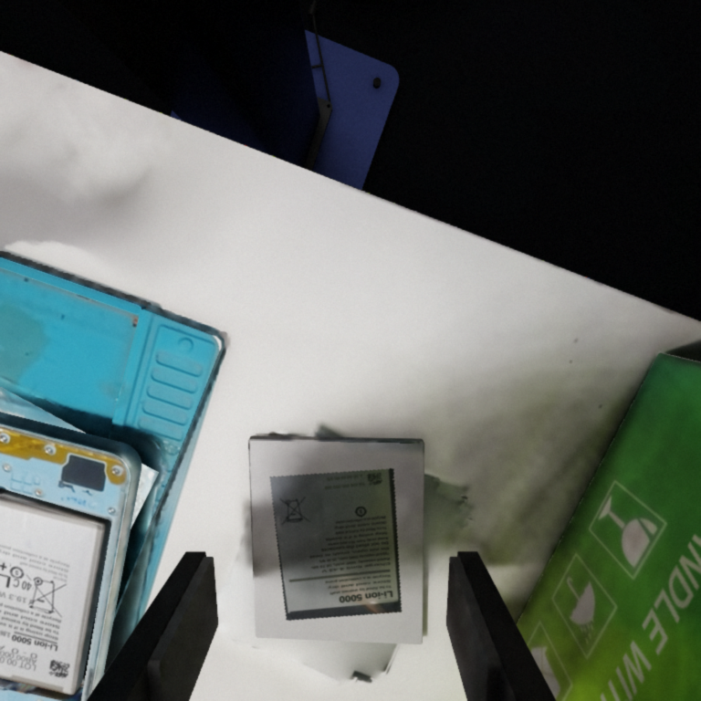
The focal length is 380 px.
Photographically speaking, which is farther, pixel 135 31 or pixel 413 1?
pixel 413 1

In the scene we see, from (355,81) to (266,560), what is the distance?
88.4 cm

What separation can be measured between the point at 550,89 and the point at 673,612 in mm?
990

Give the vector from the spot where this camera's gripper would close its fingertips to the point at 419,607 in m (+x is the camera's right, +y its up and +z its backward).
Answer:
(0.034, -0.022, -0.024)

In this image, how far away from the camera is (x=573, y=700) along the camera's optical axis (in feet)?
0.395

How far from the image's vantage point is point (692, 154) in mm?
820

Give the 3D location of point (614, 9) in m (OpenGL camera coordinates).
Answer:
(0.538, 0.694, -0.771)

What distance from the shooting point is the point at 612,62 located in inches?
31.03

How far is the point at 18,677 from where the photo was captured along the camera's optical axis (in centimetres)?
14.5

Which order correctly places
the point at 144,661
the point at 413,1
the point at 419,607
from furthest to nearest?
1. the point at 413,1
2. the point at 419,607
3. the point at 144,661

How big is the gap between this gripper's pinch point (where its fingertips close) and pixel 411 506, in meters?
0.040

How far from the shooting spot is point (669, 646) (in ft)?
0.326

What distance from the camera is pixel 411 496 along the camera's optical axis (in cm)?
14.3

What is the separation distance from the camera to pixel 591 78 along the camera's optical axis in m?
0.794

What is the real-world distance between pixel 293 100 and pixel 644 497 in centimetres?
63.6

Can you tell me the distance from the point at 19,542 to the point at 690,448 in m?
0.223

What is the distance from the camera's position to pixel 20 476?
0.131 meters

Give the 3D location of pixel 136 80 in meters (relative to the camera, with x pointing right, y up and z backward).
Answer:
(-0.450, 0.567, -0.797)

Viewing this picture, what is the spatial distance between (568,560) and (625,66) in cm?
105.4

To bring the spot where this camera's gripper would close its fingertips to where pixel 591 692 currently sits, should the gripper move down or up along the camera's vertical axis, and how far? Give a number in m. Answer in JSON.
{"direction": "down", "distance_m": 0.023}

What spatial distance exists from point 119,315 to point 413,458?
4.62 inches

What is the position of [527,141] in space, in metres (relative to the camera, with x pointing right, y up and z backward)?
(0.381, 0.449, -0.816)

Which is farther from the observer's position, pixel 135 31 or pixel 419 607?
pixel 135 31

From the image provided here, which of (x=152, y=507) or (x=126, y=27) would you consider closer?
(x=152, y=507)

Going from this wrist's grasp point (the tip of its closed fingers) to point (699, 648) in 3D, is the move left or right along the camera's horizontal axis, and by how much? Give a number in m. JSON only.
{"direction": "right", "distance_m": 0.092}

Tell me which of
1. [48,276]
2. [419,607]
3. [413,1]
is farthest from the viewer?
[413,1]

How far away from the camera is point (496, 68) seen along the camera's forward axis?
31.12 inches
